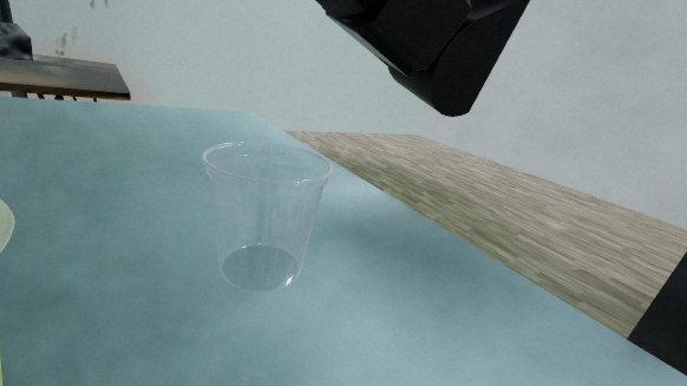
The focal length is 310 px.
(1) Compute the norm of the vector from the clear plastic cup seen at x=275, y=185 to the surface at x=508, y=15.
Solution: roughly 28.1 cm
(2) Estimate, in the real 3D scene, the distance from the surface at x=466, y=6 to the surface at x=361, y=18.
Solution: roughly 9.1 cm
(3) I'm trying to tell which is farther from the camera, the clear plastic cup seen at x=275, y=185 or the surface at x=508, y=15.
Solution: the surface at x=508, y=15
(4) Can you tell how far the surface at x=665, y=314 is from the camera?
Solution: roughly 26.1 cm
